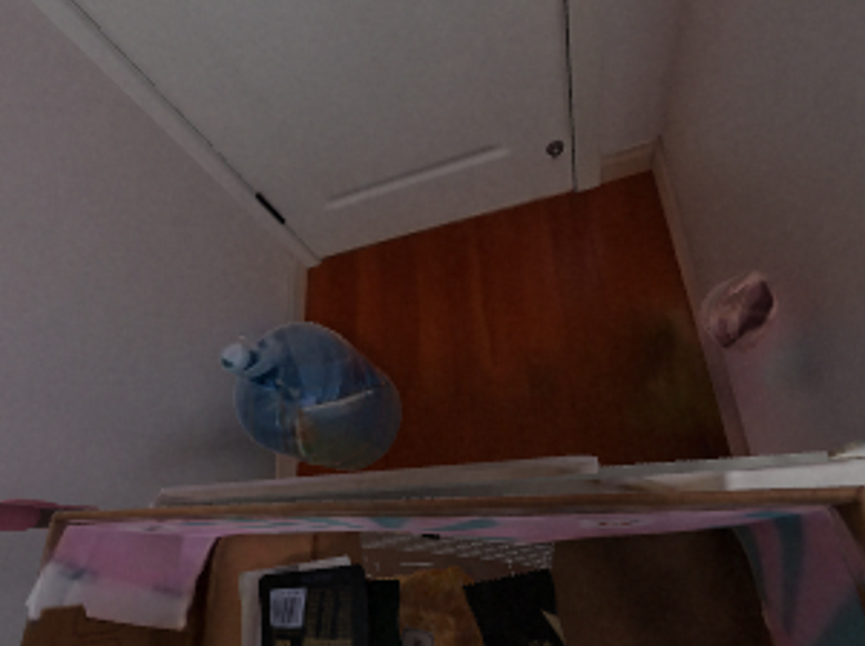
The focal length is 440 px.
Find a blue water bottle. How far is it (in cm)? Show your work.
Pixel: (317, 420)
Edges: (286, 456), (328, 330)
Size in the image = sqrt((328 - 286)^2 + (456 - 330)^2) = 133 px
True size: about 26.4 cm
Depth = focal length * true size / size in the image = 440 * 26.4 / 133 = 87.3 cm
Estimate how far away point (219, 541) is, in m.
0.30
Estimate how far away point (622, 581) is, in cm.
20.9
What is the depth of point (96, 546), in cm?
22.8
